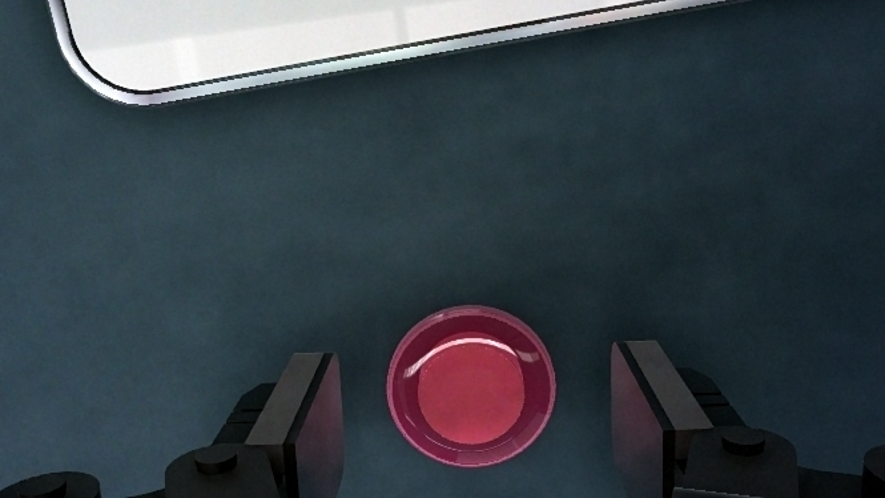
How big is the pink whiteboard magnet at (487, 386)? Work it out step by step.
True size: about 3.0 cm
Opposite edges: (387, 386), (556, 386)
Size in the image = 556 - 387 = 169 px
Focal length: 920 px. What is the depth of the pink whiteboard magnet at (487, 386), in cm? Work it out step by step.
Depth = focal length * true size / size in the image = 920 * 3.0 / 169 = 16.3 cm
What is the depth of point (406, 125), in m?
0.160
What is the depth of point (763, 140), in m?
0.160
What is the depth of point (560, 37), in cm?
15.7
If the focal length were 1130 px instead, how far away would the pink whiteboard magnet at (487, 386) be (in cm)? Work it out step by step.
Depth = focal length * true size / size in the image = 1130 * 3.0 / 169 = 20.1 cm
